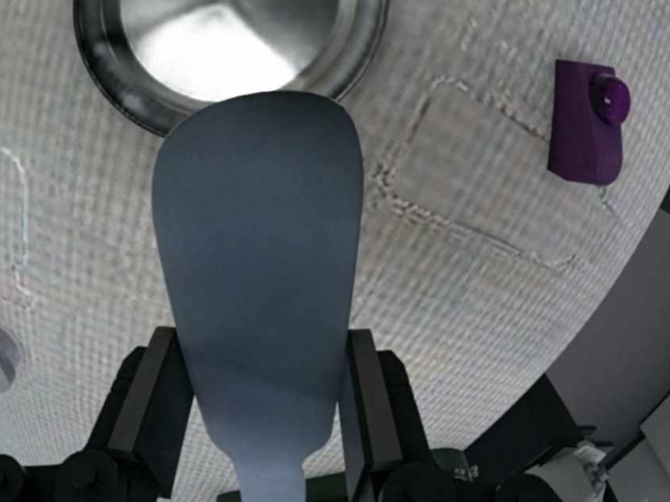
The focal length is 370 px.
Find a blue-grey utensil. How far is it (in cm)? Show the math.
Position in the image: (237, 314)
Endpoints: (172, 316), (349, 316)
Size in pixels = 349 − 172 = 177 px
Physical size ≈ 3.7 cm
Distance = focal length × physical size ÷ size in pixels = 370 × 3.7 ÷ 177 = 7.7 cm
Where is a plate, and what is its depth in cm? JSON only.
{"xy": [244, 15], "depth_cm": 14.3}
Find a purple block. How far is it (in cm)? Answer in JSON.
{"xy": [589, 157], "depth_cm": 14.1}
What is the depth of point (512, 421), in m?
0.426
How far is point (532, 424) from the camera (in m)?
0.391
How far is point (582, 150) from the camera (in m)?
0.144
